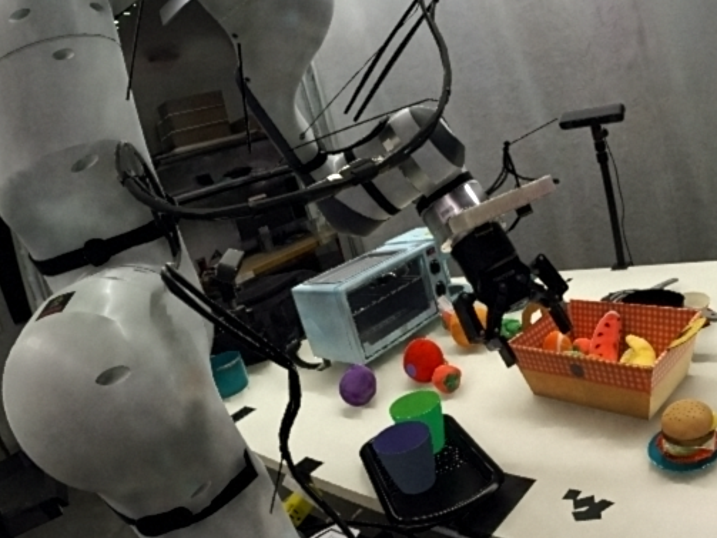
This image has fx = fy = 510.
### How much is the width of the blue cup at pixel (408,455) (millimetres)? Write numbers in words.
Sixty-six millimetres.

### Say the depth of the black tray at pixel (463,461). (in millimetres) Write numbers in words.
Six hundred seventy-seven millimetres.

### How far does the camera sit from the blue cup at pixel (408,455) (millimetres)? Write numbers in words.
Six hundred ten millimetres.

